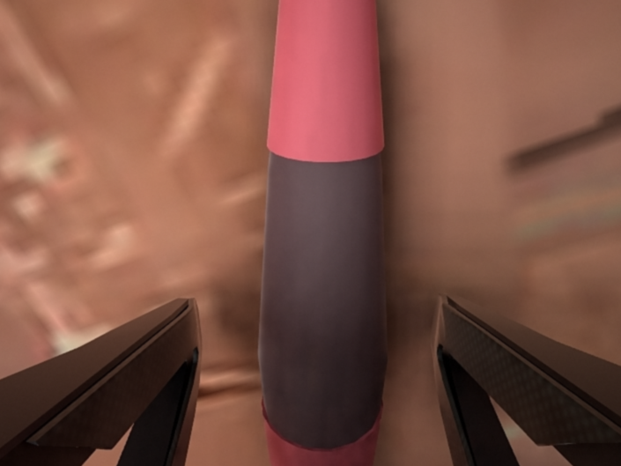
Q: What's the camera depth reading for the screwdriver handle at (343, 365)?
1) 37cm
2) 18cm
3) 4cm
4) 8cm
A: 4)
Q: What's the camera depth reading for the surface at (67, 398)?
1) 1cm
2) 5cm
3) 3cm
4) 2cm
A: 2)
Q: What's the camera depth reading for the surface at (295, 134)?
1) 2cm
2) 3cm
3) 7cm
A: 3)
Q: What's the camera depth reading for the surface at (193, 337)?
1) 4cm
2) 19cm
3) 9cm
4) 2cm
A: 3)
